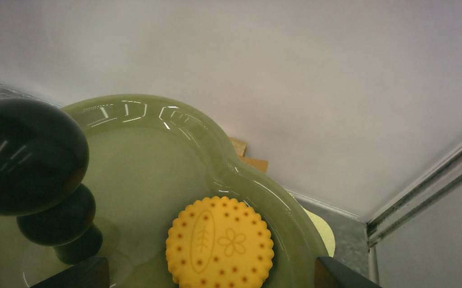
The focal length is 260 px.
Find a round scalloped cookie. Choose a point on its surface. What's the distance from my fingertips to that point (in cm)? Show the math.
Where the fingertips would meet: at (212, 273), depth: about 7.7 cm
Round scalloped cookie: at (227, 253), depth: about 11.3 cm
Forward = object depth - fingertip depth = 11.3 - 7.7 = 3.6 cm
Right of the fingertips: about 0.4 cm
Down from the fingertips: about 0.9 cm
Distance = sqrt(forward^2 + right^2 + down^2) = sqrt(3.6^2 + 0.4^2 + 0.9^2) = 3.7 cm
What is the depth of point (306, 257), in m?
0.117
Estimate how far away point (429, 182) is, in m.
0.343
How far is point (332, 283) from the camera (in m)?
0.063
